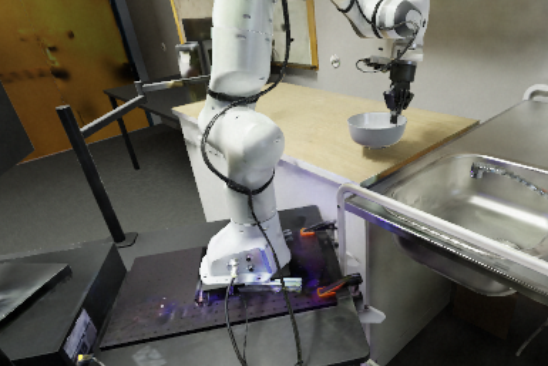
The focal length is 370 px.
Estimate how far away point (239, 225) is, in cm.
82.5
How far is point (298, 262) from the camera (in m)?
0.953
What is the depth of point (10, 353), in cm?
65.8
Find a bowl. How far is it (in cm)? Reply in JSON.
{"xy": [376, 123], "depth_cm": 117.6}
